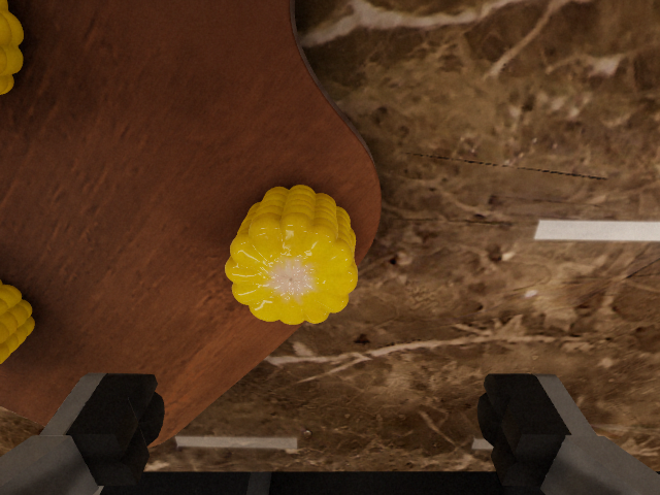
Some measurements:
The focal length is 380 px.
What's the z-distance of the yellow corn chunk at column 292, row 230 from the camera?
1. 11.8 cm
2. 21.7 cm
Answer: 1.
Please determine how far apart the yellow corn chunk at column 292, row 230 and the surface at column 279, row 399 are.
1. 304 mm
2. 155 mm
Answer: 2.
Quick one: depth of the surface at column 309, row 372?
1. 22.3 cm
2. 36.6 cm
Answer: 1.
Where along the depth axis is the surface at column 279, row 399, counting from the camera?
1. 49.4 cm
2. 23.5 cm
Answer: 2.
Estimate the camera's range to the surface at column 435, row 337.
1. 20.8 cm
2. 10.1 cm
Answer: 1.
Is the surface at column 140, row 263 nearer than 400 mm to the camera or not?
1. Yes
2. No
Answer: 1.
